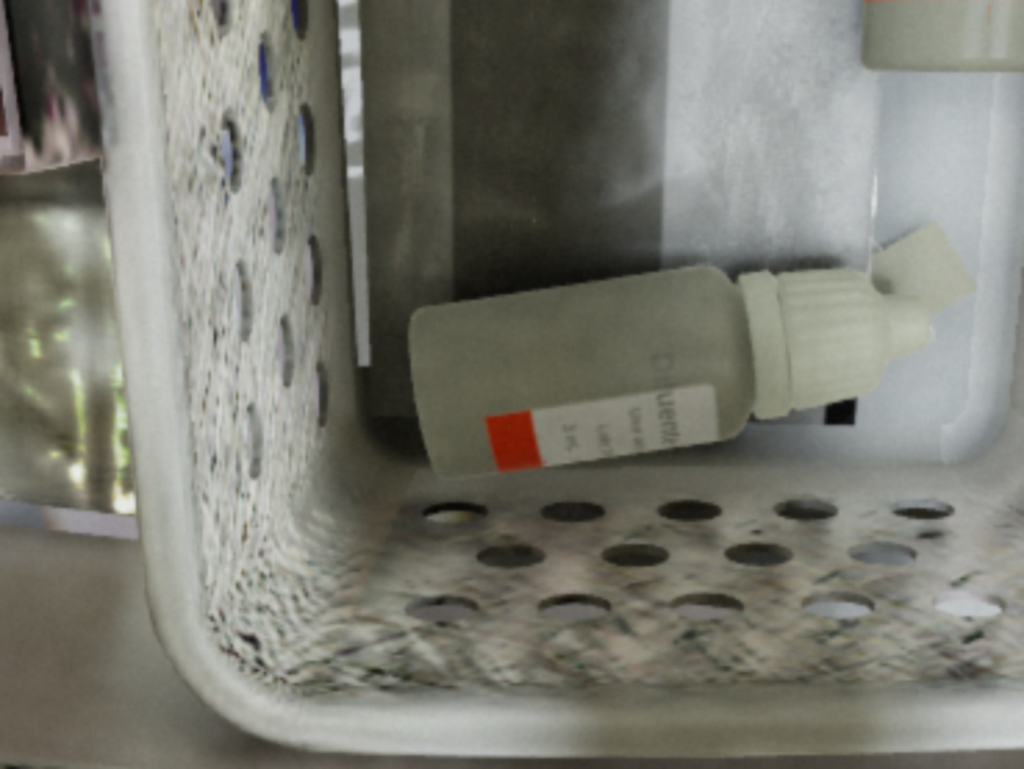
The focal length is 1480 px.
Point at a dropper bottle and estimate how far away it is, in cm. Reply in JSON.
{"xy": [609, 353], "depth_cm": 18.7}
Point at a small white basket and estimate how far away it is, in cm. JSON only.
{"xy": [237, 576], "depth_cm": 17.1}
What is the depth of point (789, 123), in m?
0.200
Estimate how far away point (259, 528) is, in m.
0.178
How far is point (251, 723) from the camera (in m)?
0.165
